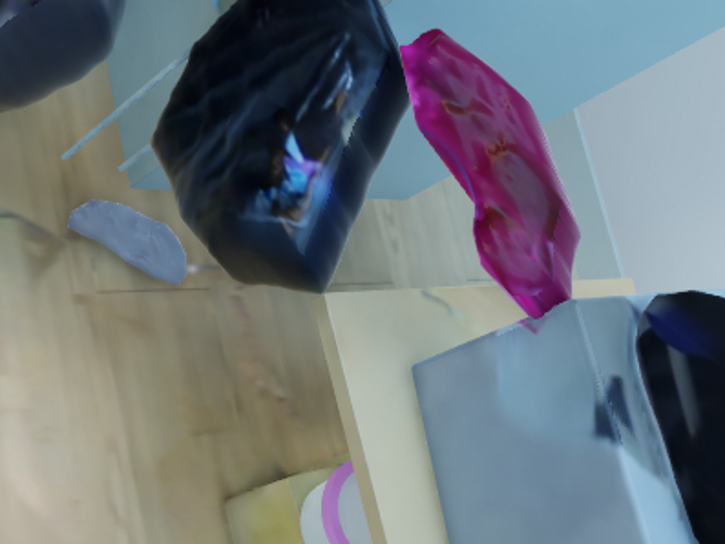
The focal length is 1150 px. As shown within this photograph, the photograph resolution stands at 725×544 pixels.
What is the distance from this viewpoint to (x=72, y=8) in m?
0.978

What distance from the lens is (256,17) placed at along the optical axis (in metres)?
0.983

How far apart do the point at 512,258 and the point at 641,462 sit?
0.192 metres

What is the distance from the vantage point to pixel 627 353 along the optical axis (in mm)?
937

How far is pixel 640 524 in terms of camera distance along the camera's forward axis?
0.874 m

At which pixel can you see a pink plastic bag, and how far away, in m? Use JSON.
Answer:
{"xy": [503, 134], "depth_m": 0.913}

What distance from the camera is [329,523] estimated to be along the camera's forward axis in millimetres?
1114

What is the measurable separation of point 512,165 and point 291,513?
472 mm

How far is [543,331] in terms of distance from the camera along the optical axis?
0.940 m

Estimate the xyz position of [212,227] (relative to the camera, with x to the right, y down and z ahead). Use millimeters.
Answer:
(-127, -38, 983)

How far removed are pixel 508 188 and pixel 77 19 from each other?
396 millimetres

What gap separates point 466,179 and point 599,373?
0.187 meters

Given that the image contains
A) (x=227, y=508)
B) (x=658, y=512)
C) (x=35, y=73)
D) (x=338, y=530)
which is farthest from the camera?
(x=227, y=508)

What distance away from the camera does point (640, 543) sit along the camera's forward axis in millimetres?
874

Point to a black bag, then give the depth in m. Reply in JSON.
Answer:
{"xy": [325, 117], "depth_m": 0.947}

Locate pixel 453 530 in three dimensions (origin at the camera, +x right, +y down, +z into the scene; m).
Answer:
(0.081, 0.230, 1.016)

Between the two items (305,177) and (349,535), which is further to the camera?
(349,535)

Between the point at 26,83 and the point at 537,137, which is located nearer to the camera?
the point at 537,137

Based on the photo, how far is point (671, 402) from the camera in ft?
2.962
